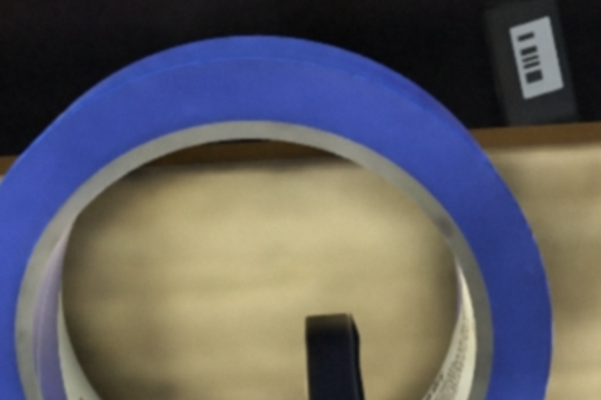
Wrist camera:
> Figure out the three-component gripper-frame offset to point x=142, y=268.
left: 0.062 metres; up: 0.004 metres; forward: 0.032 metres
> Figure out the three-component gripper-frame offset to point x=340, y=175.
left: 0.025 metres; up: 0.022 metres; forward: 0.032 metres
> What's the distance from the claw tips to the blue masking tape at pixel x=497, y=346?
around 0.007 metres
